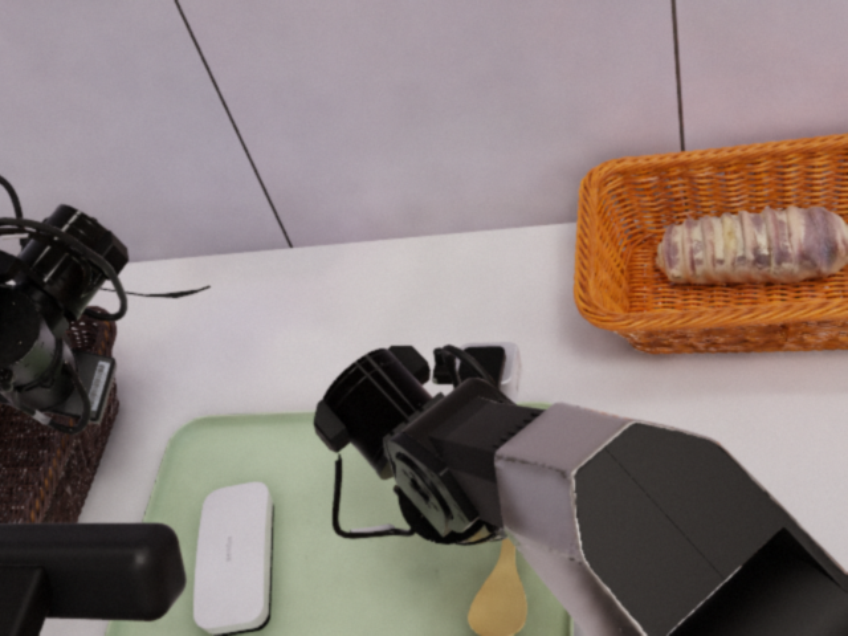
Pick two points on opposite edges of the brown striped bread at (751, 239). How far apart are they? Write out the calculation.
True size ~ 6.1 cm
Edges: (751, 213), (751, 282)
Size in pixels = 282 - 213 = 69 px
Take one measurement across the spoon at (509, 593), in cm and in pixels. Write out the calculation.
True size ~ 3.4 cm
Edges: (485, 582), (526, 601)
Size in pixels = sqrt((526 - 485)**2 + (601 - 582)**2) = 45 px
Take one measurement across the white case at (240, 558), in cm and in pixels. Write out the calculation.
True size ~ 6.3 cm
Edges: (196, 557), (272, 560)
Size in pixels = sqrt((272 - 196)**2 + (560 - 557)**2) = 76 px
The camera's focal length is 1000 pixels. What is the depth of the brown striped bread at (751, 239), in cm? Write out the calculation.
Depth = focal length * true size / size in pixels = 1000 * 6.1 / 69 = 88.4 cm
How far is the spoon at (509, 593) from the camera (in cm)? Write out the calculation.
Depth = focal length * true size / size in pixels = 1000 * 3.4 / 45 = 75.6 cm
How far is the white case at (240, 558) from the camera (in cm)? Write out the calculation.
Depth = focal length * true size / size in pixels = 1000 * 6.3 / 76 = 82.9 cm
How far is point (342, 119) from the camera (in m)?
0.954
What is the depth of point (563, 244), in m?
0.984
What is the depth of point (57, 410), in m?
0.756
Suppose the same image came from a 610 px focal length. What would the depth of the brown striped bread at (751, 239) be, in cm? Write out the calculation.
Depth = focal length * true size / size in pixels = 610 * 6.1 / 69 = 53.9 cm
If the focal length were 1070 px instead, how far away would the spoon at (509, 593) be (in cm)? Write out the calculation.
Depth = focal length * true size / size in pixels = 1070 * 3.4 / 45 = 80.8 cm
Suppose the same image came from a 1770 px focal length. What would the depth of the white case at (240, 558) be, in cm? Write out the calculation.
Depth = focal length * true size / size in pixels = 1770 * 6.3 / 76 = 146.7 cm
